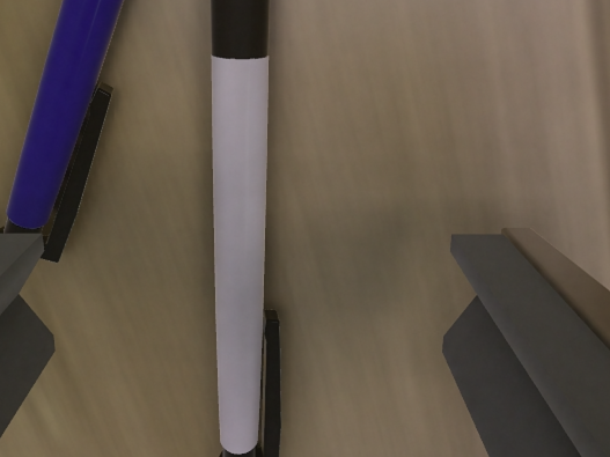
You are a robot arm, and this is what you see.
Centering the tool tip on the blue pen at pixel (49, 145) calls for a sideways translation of 3.7 cm left.
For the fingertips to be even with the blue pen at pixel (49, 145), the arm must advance 2.0 cm.
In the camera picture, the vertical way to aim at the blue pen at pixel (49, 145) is up.
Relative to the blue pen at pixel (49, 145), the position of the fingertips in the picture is lower.
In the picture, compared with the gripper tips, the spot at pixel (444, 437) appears lower.
